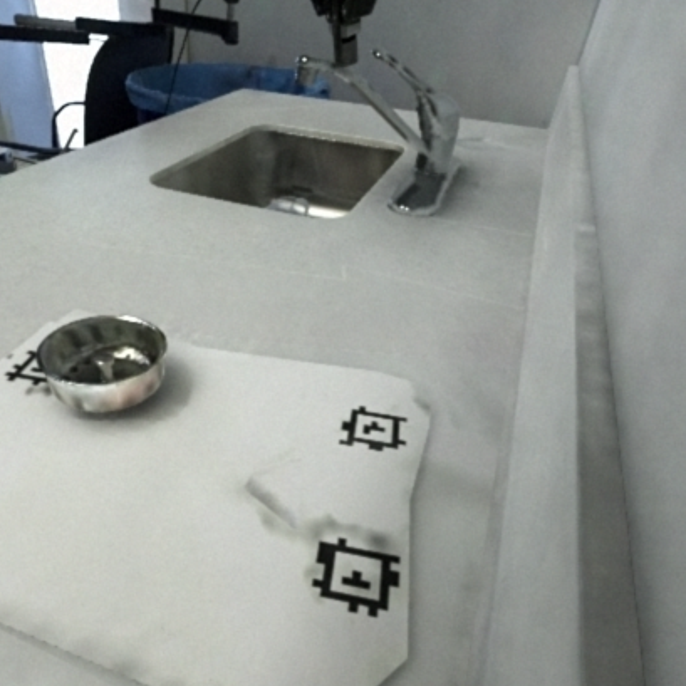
Q1. I'm wondering how far the spot at pixel (519, 247) is from the chrome faucet fixture at pixel (411, 188). Give it in centimeters. Round it.
A1. 16 cm.

Q2. In three-dimensional space, how far apart are the white paper sheet at pixel (269, 571) and the chrome tap lever handle at pixel (446, 113)? Give it in centimeters. Round it.
A2. 62 cm.

Q3. How far is the spot at pixel (393, 604) to the spot at pixel (294, 665)? Give it in centimeters. Round it.
A3. 5 cm.

Q4. Check the photo: how much farther is the chrome faucet fixture at pixel (411, 188) than the white paper sheet at pixel (269, 571)? Give it in centimeters. Round it.
A4. 46 cm.

Q5. Hey, which is nearer the camera, the chrome tap lever handle at pixel (446, 113) or the spot at pixel (106, 584)?
A5. The spot at pixel (106, 584).

Q6. what is distance of the spot at pixel (651, 317) to the camera
Give it in centimeters. Round it.
A6. 22 cm.

Q7. What's nearer the camera in this picture, the spot at pixel (155, 500) or the spot at pixel (294, 665)?
A7. The spot at pixel (294, 665).

Q8. Guess how far the spot at pixel (393, 604) is from the lens. Give it in centimeters. Round it.
A8. 24 cm.

